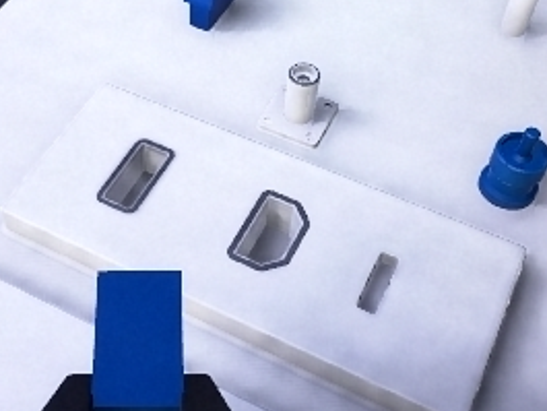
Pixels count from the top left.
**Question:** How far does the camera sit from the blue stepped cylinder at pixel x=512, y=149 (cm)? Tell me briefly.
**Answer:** The depth is 22 cm.

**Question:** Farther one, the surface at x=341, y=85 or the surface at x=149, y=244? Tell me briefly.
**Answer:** The farther one is the surface at x=341, y=85.

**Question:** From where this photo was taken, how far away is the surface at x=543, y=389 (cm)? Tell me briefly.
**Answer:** The depth is 20 cm.

